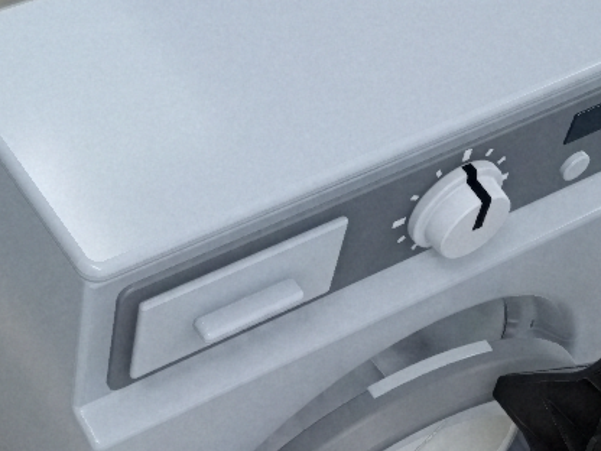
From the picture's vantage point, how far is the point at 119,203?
63.5 centimetres

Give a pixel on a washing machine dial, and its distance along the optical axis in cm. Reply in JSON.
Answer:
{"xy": [461, 208], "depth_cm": 71.4}

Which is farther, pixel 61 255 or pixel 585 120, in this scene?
pixel 585 120

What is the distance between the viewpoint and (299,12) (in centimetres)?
72.1

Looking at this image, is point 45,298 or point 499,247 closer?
point 45,298

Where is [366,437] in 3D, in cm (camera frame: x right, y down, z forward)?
(3.1, 9.9, 76.9)

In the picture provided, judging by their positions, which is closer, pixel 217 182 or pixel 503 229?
pixel 217 182

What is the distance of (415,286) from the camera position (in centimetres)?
75.9

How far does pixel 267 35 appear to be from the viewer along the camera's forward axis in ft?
2.323

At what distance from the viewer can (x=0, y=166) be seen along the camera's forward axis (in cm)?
65.2

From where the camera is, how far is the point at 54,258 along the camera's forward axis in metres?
0.638

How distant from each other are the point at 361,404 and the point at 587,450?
11.8cm

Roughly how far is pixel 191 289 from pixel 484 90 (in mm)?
158

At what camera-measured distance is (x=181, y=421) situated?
70.6 cm

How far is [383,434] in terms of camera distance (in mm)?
770

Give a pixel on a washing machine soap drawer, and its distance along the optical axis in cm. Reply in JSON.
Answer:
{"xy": [175, 327], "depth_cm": 66.5}

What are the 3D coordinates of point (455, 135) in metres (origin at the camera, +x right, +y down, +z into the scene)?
(0.066, -0.038, 0.698)

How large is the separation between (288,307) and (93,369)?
8.4 cm

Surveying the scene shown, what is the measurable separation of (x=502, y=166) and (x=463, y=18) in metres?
0.069
